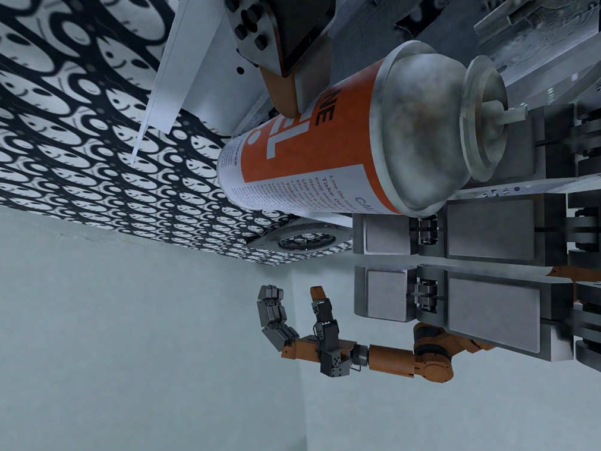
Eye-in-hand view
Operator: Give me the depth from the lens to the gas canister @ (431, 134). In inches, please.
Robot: About 3.0 in.
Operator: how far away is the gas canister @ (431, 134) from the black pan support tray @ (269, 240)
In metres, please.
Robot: About 0.443 m.
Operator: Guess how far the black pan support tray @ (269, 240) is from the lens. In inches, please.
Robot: About 19.7 in.
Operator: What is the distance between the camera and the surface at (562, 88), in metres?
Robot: About 0.219 m.
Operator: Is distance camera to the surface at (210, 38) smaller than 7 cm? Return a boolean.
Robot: False
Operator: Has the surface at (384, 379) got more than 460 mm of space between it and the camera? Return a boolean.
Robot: True
